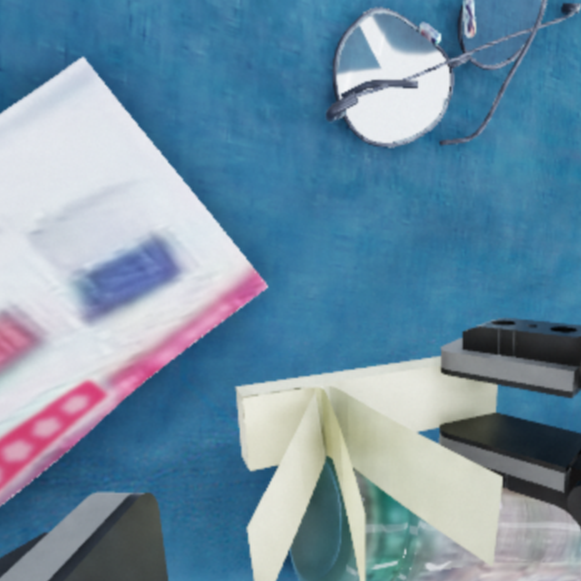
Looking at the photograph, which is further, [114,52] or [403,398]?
[114,52]

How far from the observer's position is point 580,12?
0.24 m

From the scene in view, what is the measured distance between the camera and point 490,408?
0.14m

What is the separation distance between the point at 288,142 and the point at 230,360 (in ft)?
0.30

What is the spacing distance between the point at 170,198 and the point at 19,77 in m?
0.06

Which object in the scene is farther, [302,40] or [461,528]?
[302,40]

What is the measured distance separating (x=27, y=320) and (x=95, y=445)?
2.32 inches

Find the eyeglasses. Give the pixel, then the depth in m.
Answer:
(372,57), 0.216 m

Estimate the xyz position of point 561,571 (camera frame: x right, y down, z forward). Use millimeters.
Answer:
(129, 135, 212)

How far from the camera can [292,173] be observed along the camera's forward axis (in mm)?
216

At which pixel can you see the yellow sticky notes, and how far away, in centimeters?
(443,476), 9.2 centimeters

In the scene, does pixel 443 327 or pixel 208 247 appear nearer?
pixel 208 247

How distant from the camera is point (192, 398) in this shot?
21.6cm

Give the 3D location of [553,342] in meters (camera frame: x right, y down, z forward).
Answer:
(0.063, 0.012, 0.112)

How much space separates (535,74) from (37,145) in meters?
0.21

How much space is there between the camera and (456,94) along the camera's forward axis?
9.10 inches

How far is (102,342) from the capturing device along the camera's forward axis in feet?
0.60

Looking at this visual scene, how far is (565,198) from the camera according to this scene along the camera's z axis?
0.26m

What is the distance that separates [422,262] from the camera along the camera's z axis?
23.7 cm
